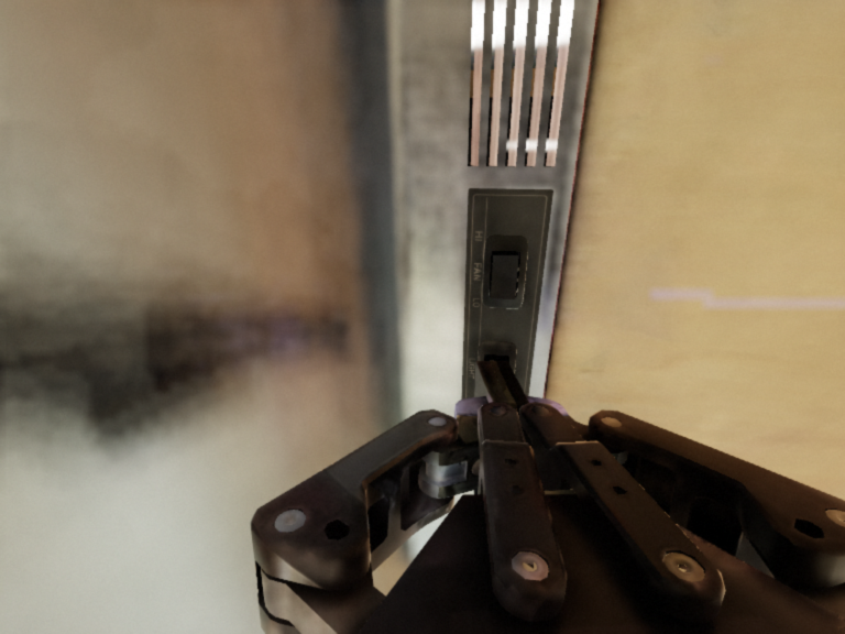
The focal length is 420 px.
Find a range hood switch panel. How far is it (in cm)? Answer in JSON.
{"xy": [535, 207], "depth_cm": 15.3}
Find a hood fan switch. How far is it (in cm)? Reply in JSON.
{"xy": [507, 284], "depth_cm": 16.4}
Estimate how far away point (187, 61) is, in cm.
8.8
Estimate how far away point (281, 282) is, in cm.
12.2
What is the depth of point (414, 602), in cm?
6.9
